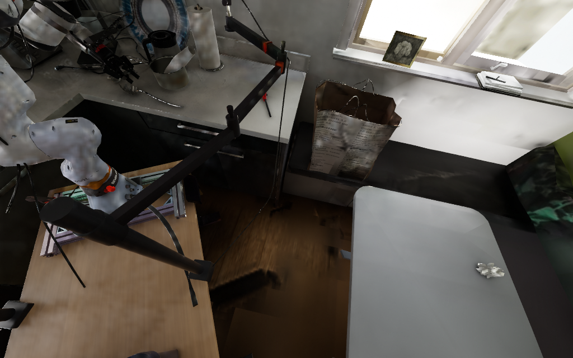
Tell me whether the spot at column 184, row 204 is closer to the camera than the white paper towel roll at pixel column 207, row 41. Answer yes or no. Yes
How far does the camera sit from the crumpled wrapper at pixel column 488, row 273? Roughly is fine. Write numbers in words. Thirty-four inches
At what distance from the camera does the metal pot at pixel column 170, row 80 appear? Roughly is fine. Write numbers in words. Forty inches
